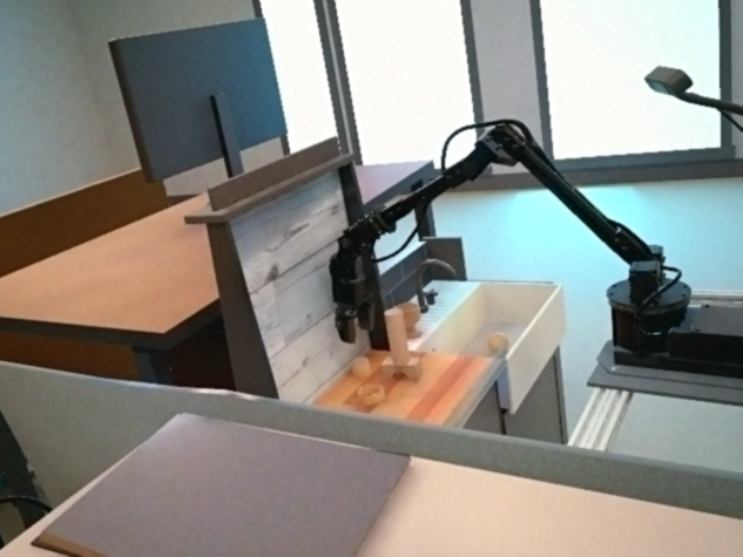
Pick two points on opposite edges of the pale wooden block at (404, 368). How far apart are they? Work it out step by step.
Actual span ≈ 6.5 cm
Edge pixels: (382, 368), (422, 368)
Span in the image = 422 - 382 = 40 px
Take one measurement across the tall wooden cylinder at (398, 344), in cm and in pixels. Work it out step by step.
Actual span ≈ 9.6 cm
Edge pixels: (392, 308), (402, 365)
Span in the image = sqrt((402 - 392)^2 + (365 - 308)^2) = 58 px
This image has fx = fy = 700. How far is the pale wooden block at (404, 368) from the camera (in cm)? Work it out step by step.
Depth = focal length * actual span / span in the image = 700 * 6.5 / 40 = 113.8 cm
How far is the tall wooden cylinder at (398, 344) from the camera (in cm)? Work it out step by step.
Depth = focal length * actual span / span in the image = 700 * 9.6 / 58 = 115.9 cm
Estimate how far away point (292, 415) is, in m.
0.777
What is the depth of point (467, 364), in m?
1.174
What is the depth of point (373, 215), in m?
1.056
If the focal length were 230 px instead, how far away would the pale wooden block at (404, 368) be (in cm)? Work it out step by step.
Depth = focal length * actual span / span in the image = 230 * 6.5 / 40 = 37.4 cm
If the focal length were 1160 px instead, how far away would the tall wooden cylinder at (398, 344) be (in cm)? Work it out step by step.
Depth = focal length * actual span / span in the image = 1160 * 9.6 / 58 = 192.0 cm
